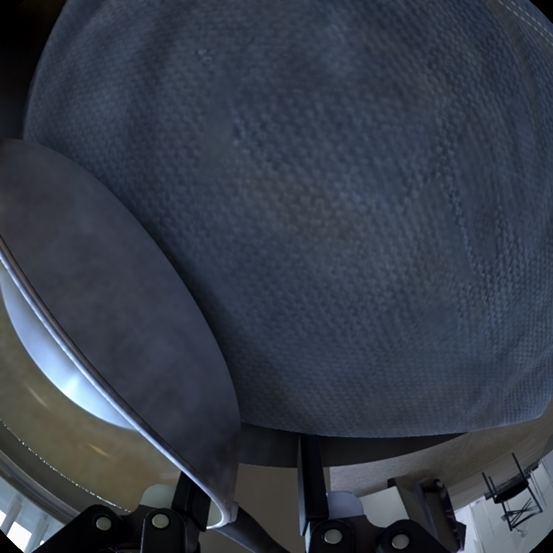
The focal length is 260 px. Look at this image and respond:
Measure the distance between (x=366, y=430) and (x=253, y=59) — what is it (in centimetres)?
20.2

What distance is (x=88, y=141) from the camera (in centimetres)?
8.7

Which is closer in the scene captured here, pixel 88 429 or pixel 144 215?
pixel 144 215

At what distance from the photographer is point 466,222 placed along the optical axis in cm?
8.9

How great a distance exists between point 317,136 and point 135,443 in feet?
0.843

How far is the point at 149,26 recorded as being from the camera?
0.064 metres

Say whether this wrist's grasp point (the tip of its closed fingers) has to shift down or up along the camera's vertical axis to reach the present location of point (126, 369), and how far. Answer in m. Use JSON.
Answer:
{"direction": "up", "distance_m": 0.052}

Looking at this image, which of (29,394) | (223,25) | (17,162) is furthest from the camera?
(29,394)

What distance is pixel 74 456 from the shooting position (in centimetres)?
14.8

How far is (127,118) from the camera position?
3.27 inches

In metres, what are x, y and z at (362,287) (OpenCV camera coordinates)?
(0.035, 0.005, 0.102)

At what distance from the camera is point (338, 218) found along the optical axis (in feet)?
0.309

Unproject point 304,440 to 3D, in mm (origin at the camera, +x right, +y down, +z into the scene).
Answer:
(10, 61, 82)

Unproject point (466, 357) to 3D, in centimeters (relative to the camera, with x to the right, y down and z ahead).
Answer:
(11.0, 4.7, 11.5)

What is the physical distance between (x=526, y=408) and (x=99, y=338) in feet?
0.912

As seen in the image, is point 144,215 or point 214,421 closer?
point 214,421

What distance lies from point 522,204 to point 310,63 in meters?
0.114

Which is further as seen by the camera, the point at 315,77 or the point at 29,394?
the point at 29,394

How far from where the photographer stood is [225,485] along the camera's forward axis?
0.206 ft

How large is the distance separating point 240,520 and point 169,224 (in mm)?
181

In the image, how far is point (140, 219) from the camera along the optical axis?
0.100m

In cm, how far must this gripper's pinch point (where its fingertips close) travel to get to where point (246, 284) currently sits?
7.0

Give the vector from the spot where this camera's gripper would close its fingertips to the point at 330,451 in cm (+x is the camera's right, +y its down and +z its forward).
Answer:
(5.1, 6.6, 7.7)

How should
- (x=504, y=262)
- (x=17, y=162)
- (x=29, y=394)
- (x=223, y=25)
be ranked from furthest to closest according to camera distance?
(x=29, y=394) → (x=504, y=262) → (x=223, y=25) → (x=17, y=162)

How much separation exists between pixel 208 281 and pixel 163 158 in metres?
0.056

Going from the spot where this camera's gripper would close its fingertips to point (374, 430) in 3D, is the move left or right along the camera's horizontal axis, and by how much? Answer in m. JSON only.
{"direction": "right", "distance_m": 0.071}

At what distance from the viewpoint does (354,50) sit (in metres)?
0.068
